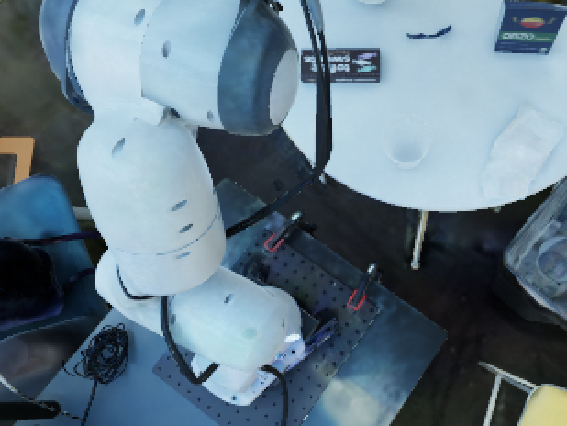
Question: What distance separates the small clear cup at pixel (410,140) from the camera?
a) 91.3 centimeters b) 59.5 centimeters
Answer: a)

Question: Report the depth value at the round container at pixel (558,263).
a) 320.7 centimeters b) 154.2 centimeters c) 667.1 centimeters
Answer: b)

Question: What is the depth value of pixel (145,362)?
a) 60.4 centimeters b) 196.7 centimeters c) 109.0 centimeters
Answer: c)

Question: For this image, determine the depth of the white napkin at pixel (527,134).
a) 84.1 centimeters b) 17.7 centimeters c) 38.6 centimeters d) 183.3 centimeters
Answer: a)

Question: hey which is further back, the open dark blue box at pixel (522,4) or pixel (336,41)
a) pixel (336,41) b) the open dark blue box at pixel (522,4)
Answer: a)

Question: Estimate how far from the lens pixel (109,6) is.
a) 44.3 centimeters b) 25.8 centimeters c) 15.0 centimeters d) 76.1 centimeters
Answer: a)

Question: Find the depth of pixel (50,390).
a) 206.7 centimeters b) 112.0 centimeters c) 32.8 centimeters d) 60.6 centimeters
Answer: b)

